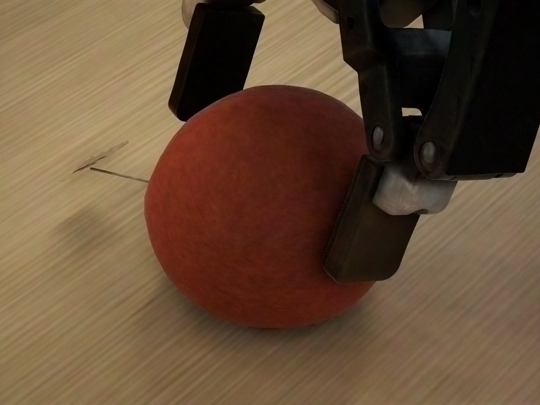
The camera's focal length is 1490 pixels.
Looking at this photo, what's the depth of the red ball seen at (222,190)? 40.1 centimeters
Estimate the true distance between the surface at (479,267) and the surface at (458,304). 1.9 centimeters
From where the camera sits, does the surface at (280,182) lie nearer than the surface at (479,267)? yes
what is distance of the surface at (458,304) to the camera 45.6 centimeters
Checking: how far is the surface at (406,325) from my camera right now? 44.9 centimeters
